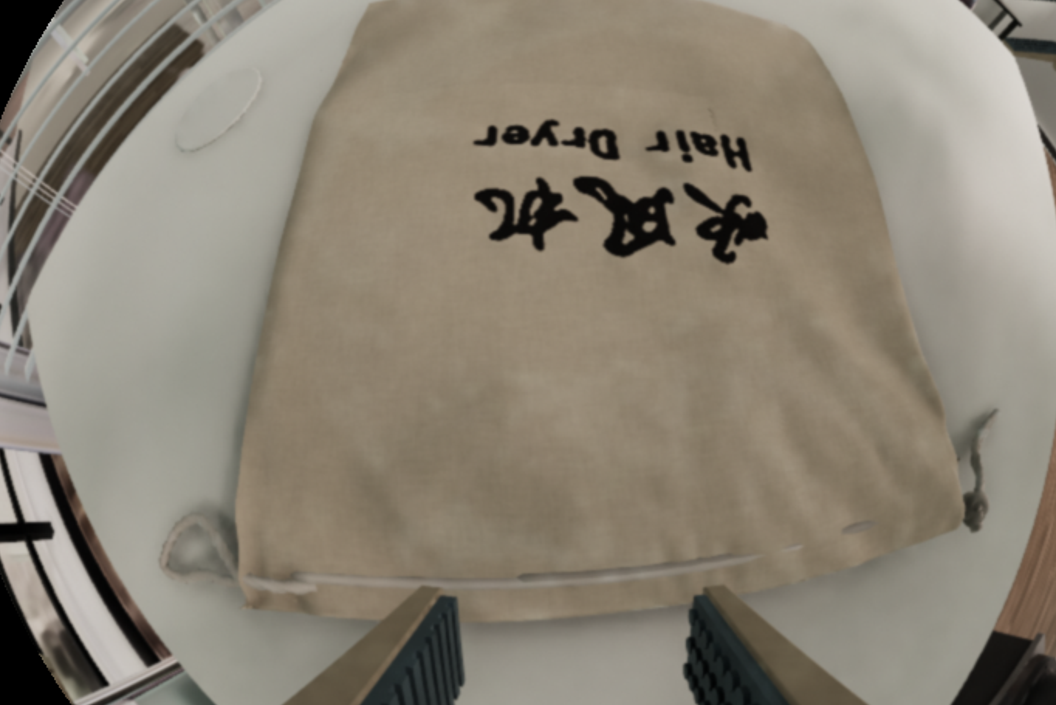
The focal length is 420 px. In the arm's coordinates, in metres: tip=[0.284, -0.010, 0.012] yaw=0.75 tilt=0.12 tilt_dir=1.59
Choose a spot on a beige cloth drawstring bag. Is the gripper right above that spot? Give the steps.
Beige cloth drawstring bag: at (615, 400)
Spot straight below the gripper: (560, 576)
Offset right in the image ≈ 0.017 m
Offset up in the image ≈ 0.050 m
Image right, in the arm's axes = (cos(yaw), sin(yaw)) = (cos(0.75), sin(0.75)) = (0.732, 0.682)
Image up, in the arm's axes = (-sin(yaw), cos(yaw)) = (-0.682, 0.732)
Move = offset right × image right + offset up × image up = 0.017 × (0.732, 0.682) + 0.050 × (-0.682, 0.732) = (-0.022, 0.048) m
Goal = tip + move = (0.284, -0.010) + (-0.022, 0.048) = (0.262, 0.038) m
Length of the move = √((-0.022)² + 0.048²) = 0.053 m
Lined up (within 0.02 m)? 0.053 ≥ 0.02, so no
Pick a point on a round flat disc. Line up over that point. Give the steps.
Round flat disc: at (216, 107)
Spot straight below the gripper: (560, 576)
Offset right in the image ≈ -0.189 m
Offset up in the image ≈ 0.198 m
Image right, in the arm's axes = (cos(yaw), sin(yaw)) = (cos(0.75), sin(0.75)) = (0.732, 0.682)
Image up, in the arm's axes = (-sin(yaw), cos(yaw)) = (-0.682, 0.732)
Move = offset right × image right + offset up × image up = -0.189 × (0.732, 0.682) + 0.198 × (-0.682, 0.732) = (-0.273, 0.016) m
Goal = tip + move = (0.284, -0.010) + (-0.273, 0.016) = (0.011, 0.006) m
Length of the move = √((-0.273)² + 0.016²) = 0.273 m
Lined up before moving (within 0.02 m)? 0.273 ≥ 0.02, so no
